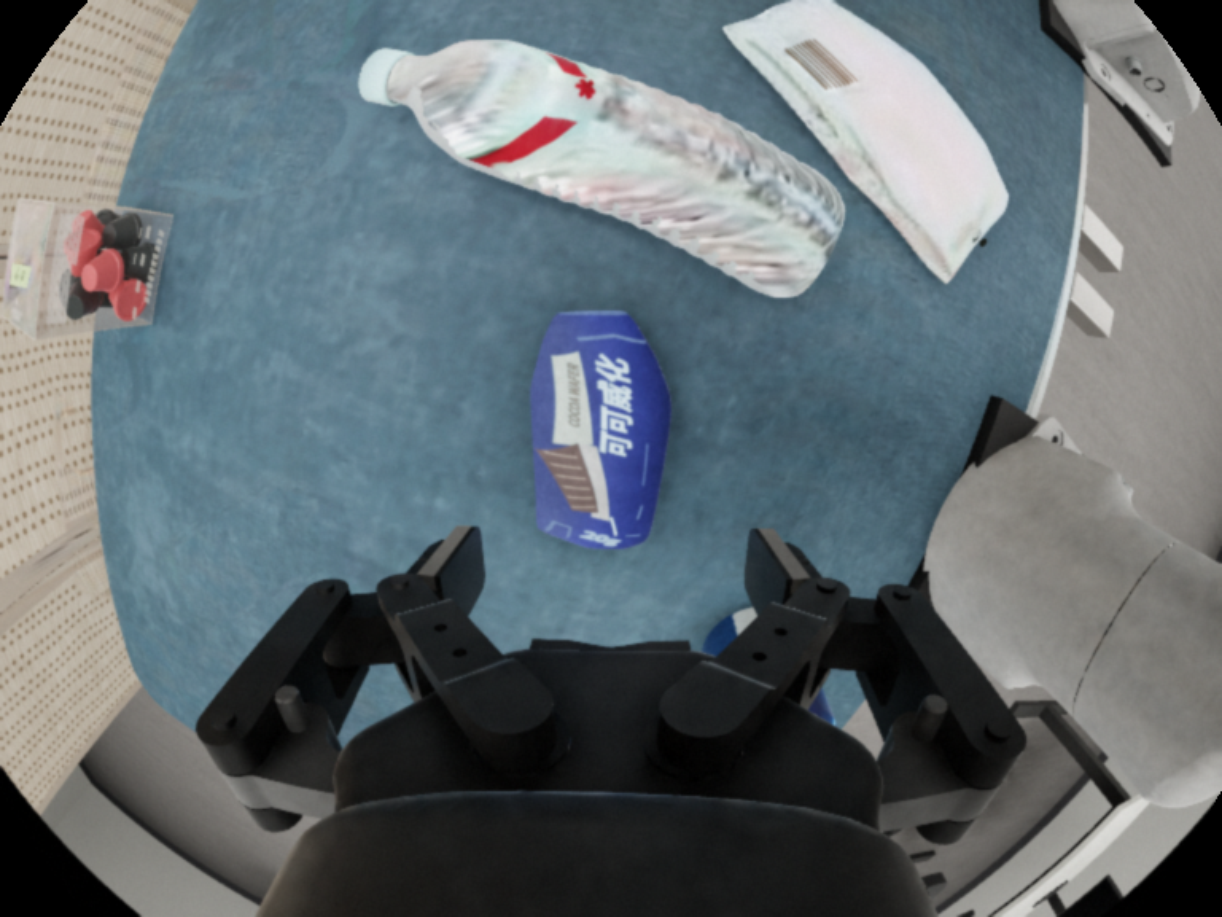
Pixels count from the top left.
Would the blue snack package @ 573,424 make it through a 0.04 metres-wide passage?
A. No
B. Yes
A. No
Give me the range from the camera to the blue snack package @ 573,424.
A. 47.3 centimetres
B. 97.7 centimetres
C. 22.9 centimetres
C. 22.9 centimetres
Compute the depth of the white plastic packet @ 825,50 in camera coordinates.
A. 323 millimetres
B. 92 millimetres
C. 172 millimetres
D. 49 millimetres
C. 172 millimetres
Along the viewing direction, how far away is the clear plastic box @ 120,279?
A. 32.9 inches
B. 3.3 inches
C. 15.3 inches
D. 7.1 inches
D. 7.1 inches
